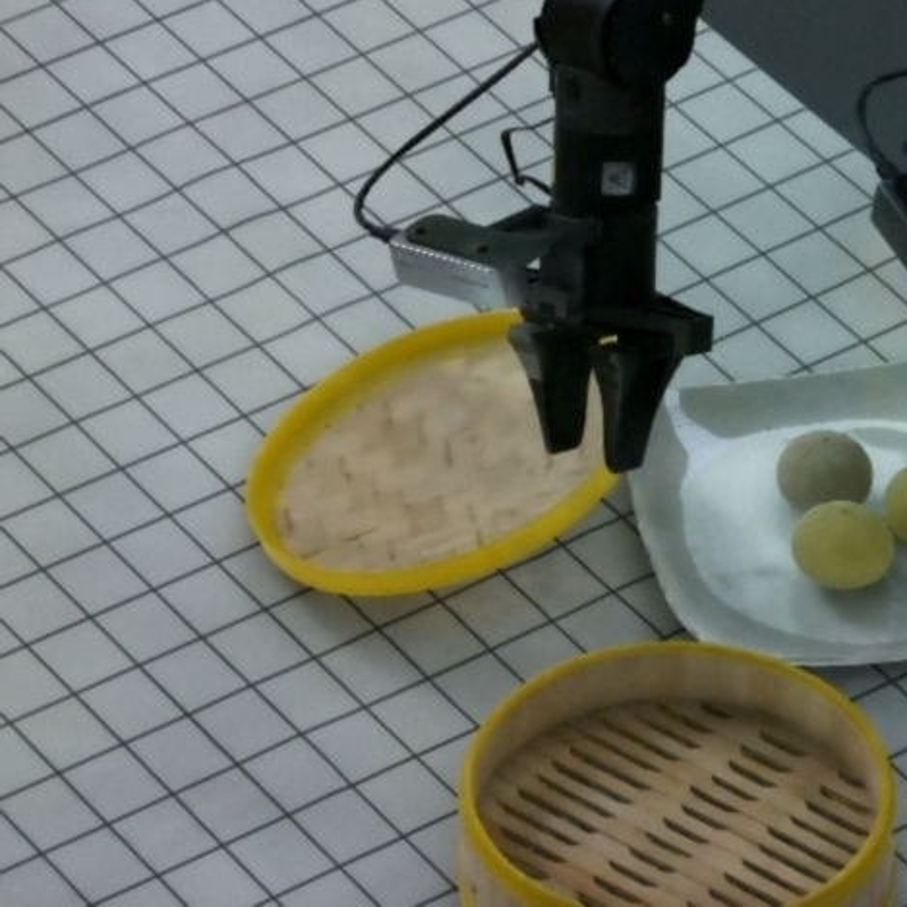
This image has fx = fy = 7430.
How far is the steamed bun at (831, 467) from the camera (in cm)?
402.5
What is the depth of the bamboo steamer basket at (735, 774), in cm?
375.8
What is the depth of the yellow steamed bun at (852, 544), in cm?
397.2
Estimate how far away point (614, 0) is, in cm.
380.9
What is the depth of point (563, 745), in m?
3.820
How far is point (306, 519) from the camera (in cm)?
398.3
